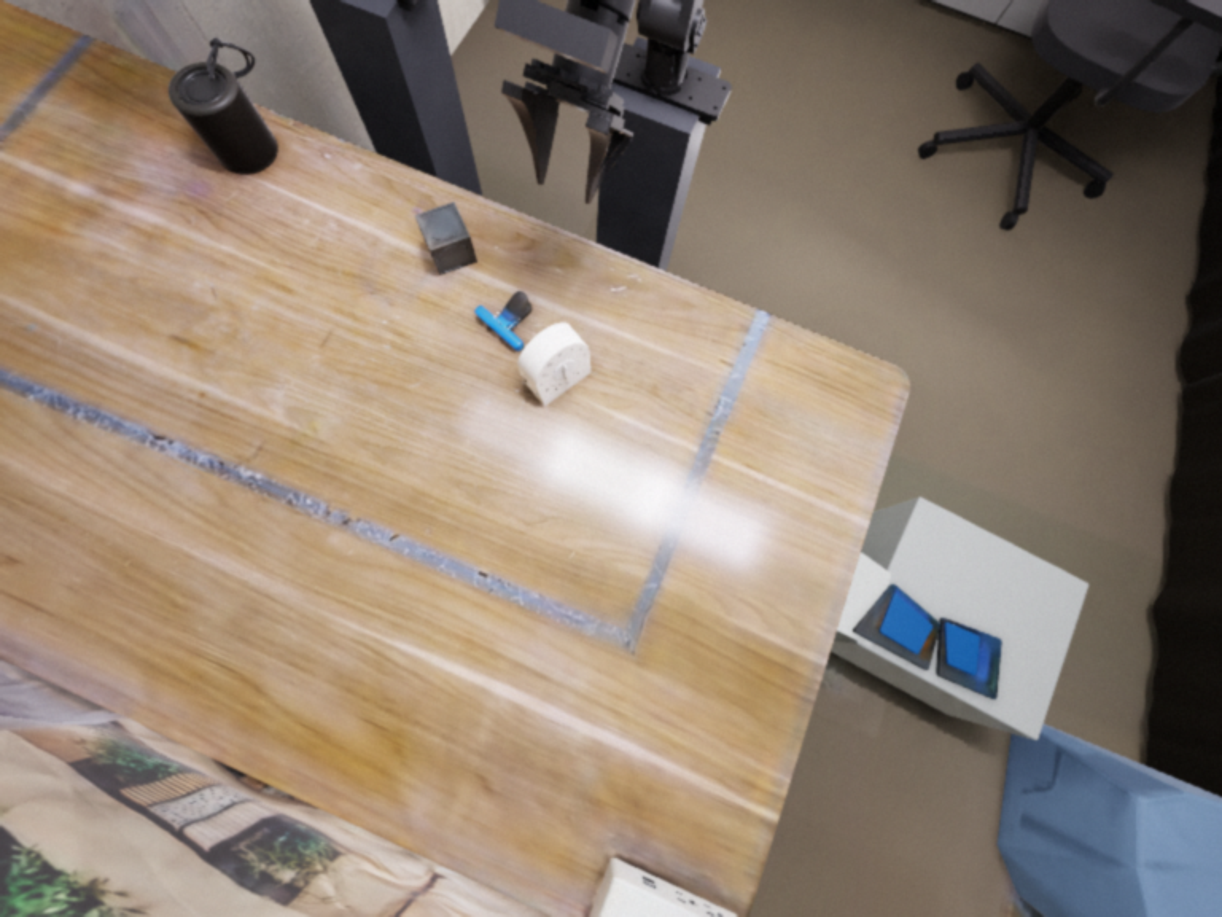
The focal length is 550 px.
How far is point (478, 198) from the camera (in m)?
0.77
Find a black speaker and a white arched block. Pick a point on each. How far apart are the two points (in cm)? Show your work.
Black speaker: pixel (228, 139), depth ≈ 70.0 cm
White arched block: pixel (570, 363), depth ≈ 65.8 cm
Difference in the image plane ≈ 52.3 cm
Depth difference = 70.0 − 65.8 = 4.2 cm
Total distance = √(difference in the image plane² + depth difference²) = √(52.3² + 4.2²) = 52.5 cm
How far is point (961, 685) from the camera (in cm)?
118.1
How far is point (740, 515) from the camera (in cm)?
67.7
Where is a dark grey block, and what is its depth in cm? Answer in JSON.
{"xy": [444, 247], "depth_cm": 69.2}
